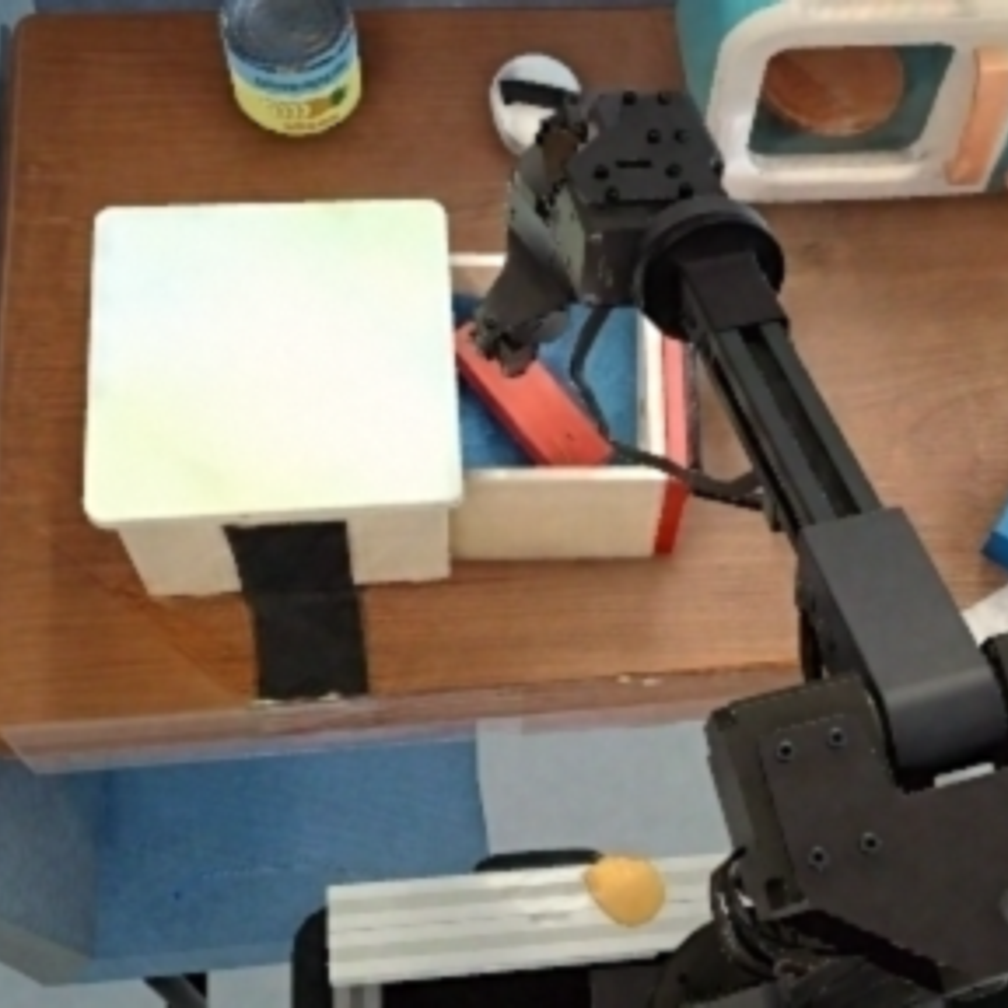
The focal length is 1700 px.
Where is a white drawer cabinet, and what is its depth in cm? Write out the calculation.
Position in the image: (250, 449)
Edge pixels: (273, 203), (273, 699)
Size in pixels = 699 - 203 = 496 px
True size ≈ 21.7 cm
Distance from the camera = focal length * true size / size in pixels = 1700 * 21.7 / 496 = 74.4 cm
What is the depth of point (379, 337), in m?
0.716
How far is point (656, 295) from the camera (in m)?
0.507
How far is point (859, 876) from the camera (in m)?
0.366
